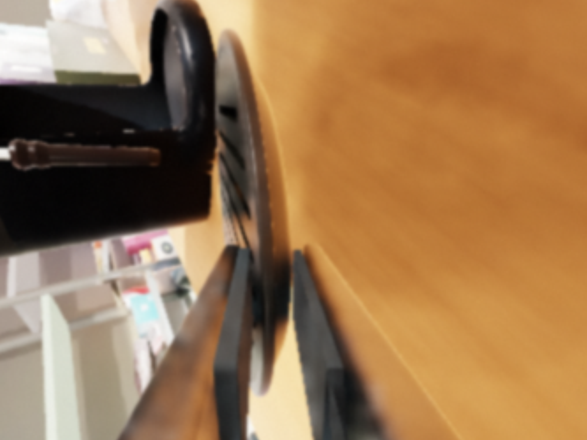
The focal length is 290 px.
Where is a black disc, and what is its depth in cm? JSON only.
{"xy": [263, 196], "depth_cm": 5.4}
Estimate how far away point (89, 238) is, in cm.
29.1
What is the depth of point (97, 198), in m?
0.263
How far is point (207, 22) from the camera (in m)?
0.235
